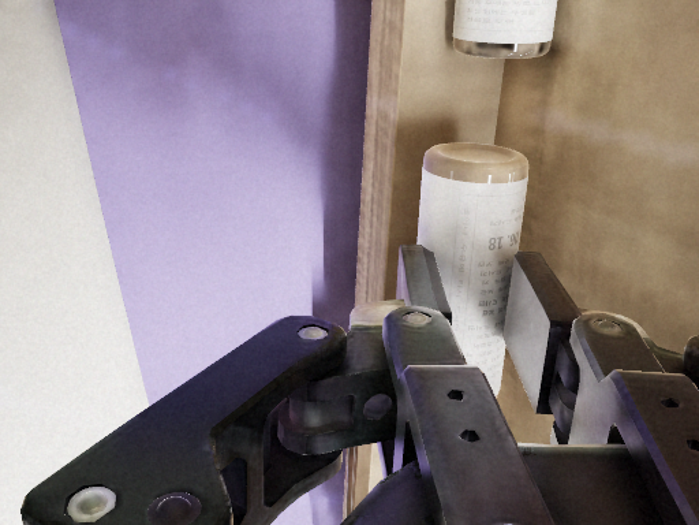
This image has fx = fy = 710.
camera to the surface at (564, 182) distance pls
Answer in cm.
17.5 cm
Ranking the surface at (59, 408) and the surface at (82, 30) by distance from the camera, which comes out farther?
the surface at (59, 408)
Along the viewing direction, how far away is the surface at (292, 15)? Answer in cm.
20.2 cm
From the camera's viewpoint, is the surface at (108, 346) closer in than the surface at (612, 338)? (Y/N)
N
Could you estimate how far the surface at (337, 397) is from the camera? Answer in cm.
11.8 cm
